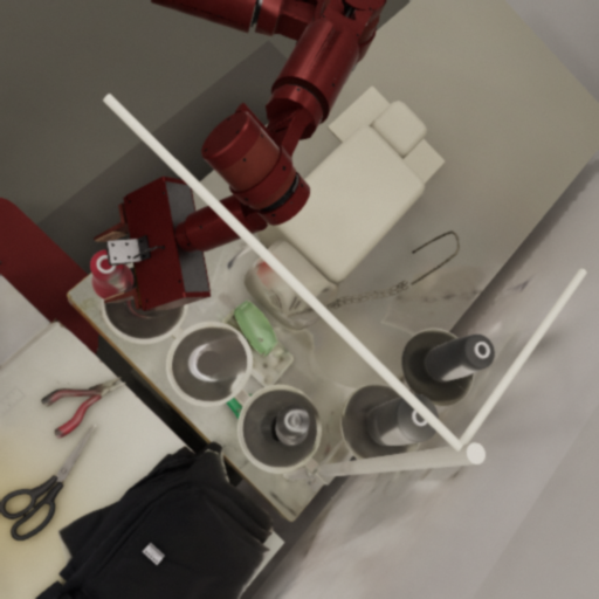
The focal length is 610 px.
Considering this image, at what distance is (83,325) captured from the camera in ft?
4.94

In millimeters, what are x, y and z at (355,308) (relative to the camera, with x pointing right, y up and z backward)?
(104, -16, -1146)

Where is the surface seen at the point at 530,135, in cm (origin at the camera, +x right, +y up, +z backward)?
(52.1, 37.0, -137.4)

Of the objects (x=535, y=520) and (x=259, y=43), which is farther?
(x=259, y=43)

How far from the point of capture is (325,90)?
2.042 ft

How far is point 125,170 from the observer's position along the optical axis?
6.146ft

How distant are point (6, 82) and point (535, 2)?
1.72m

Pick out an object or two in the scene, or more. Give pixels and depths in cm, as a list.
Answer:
- dark thread cone (447,363): 87.3 cm
- red handled pliers (71,424): 92.8 cm
- black handled scissors (59,479): 91.4 cm
- thread stand (204,349): 88.2 cm
- black garment (186,516): 91.4 cm

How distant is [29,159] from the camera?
1.79m

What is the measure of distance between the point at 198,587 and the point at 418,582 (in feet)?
1.20

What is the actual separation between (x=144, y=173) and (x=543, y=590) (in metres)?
1.65

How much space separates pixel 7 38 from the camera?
1.85 m

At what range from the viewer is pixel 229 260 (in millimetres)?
1091

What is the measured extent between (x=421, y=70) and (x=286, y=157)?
86.5cm

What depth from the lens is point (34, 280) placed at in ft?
4.90

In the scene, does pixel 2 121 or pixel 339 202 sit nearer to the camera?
pixel 339 202

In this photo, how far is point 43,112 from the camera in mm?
1835

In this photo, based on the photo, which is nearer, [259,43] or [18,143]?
[18,143]
